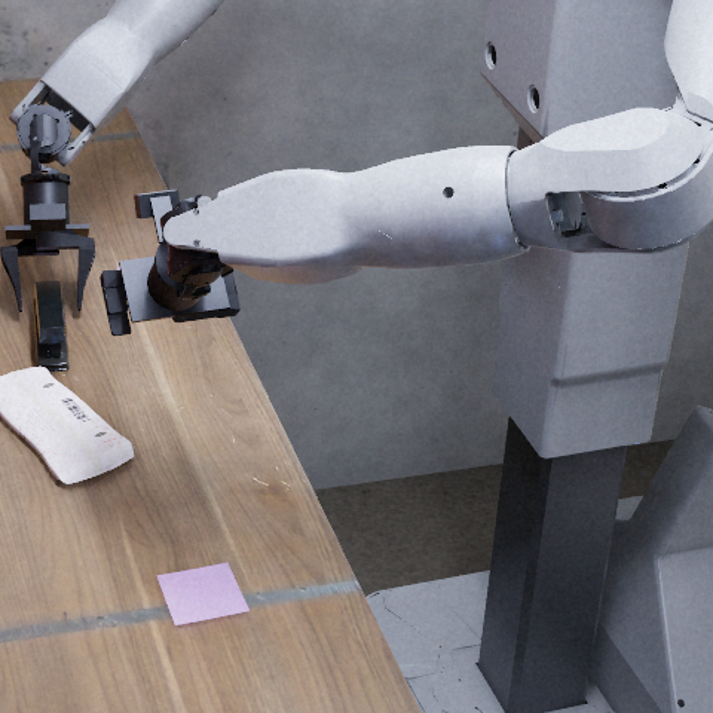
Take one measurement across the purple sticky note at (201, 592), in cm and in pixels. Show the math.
Real size ≈ 7.5 cm
Edges: (166, 600), (237, 586)
Size in pixels = √((237 − 166)² + (600 − 586)²) = 72 px
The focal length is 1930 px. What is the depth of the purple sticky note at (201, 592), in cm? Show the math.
Depth = focal length × real size ÷ size in pixels = 1930 × 7.5 ÷ 72 = 201.0 cm
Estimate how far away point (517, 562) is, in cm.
260.3
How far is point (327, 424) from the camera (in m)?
3.478
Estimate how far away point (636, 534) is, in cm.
269.8
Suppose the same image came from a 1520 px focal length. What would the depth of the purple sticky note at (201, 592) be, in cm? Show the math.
Depth = focal length × real size ÷ size in pixels = 1520 × 7.5 ÷ 72 = 158.3 cm
